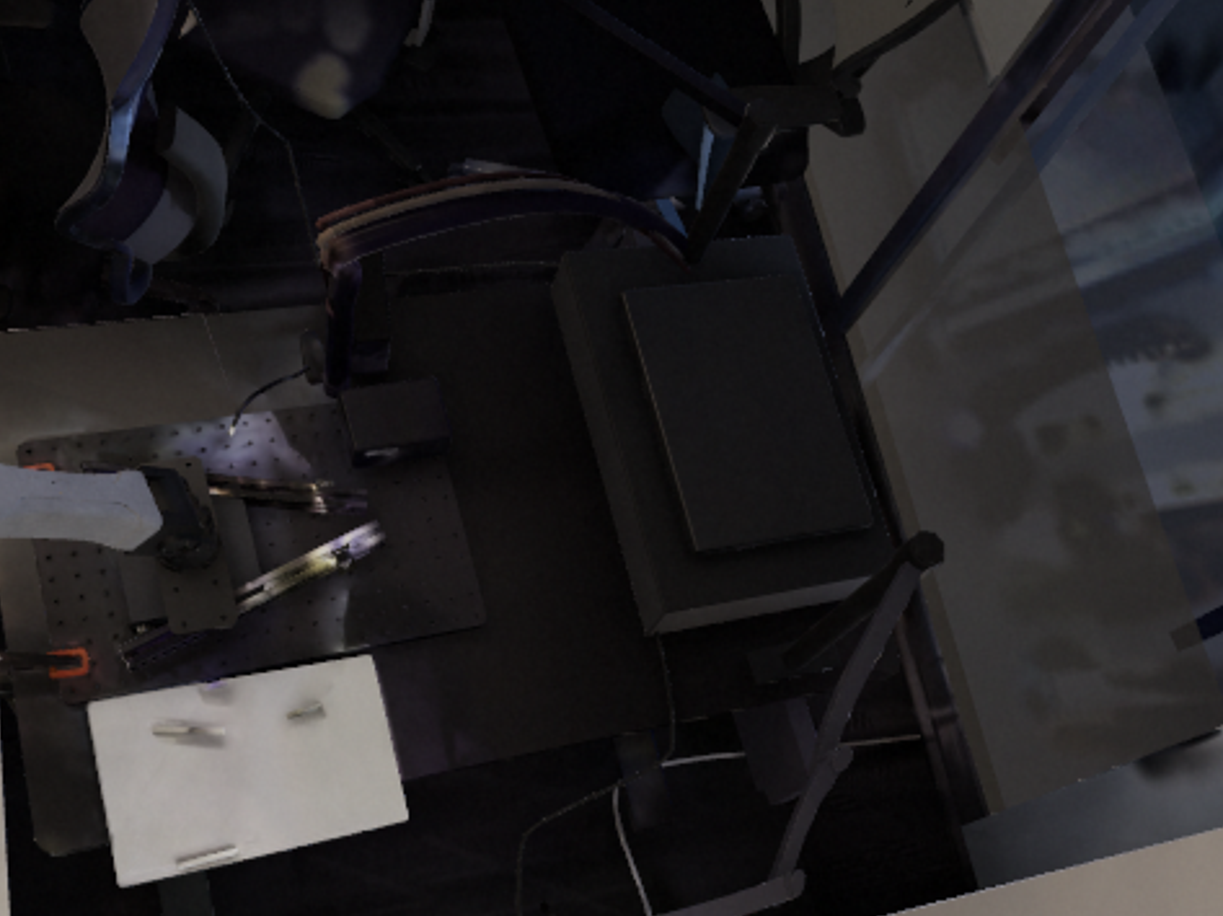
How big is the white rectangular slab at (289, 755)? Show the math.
Physical span ~ 29.7 cm
Edges: (104, 795), (390, 734)
Apparent span = sqrt((390 - 104)**2 + (795 - 734)**2) = 292 px
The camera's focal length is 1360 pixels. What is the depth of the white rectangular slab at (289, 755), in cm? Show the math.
Distance from the camera = focal length * physical span / apparent span = 1360 * 29.7 / 292 = 138.3 cm
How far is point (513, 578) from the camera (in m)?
1.622
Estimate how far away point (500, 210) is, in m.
1.406
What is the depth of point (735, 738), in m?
2.610
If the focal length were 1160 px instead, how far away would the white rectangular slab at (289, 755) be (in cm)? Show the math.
Distance from the camera = focal length * physical span / apparent span = 1160 * 29.7 / 292 = 118.0 cm
